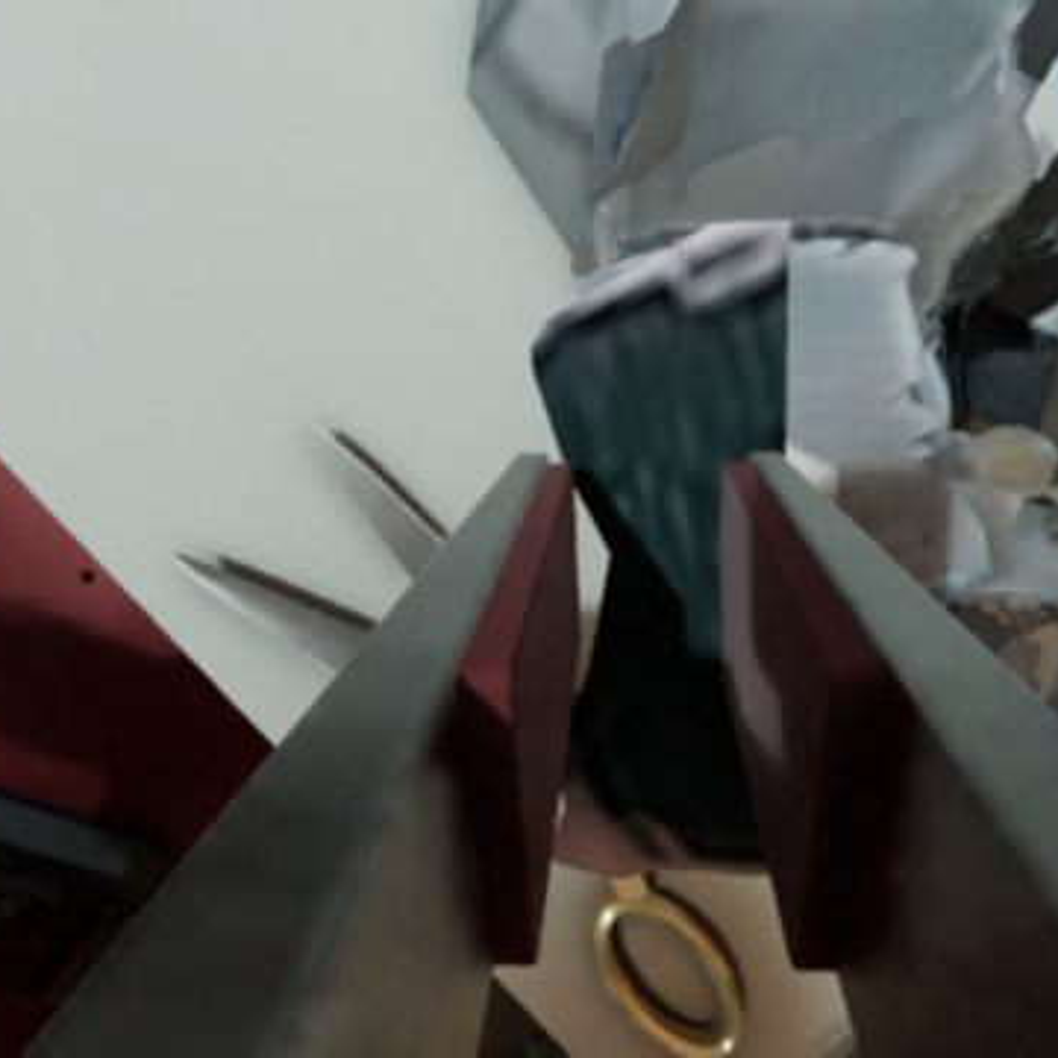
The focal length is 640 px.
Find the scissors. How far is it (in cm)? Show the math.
Position in the image: (609, 974)
Endpoints: (626, 1010), (705, 931)
Size in pixels = sqrt((705 - 626)^2 + (1010 - 931)^2) = 112 px
Physical size ≈ 3.3 cm
Depth = focal length * physical size / size in pixels = 640 * 3.3 / 112 = 18.9 cm
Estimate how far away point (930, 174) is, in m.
0.113
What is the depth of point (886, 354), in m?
0.136
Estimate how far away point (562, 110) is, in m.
0.158
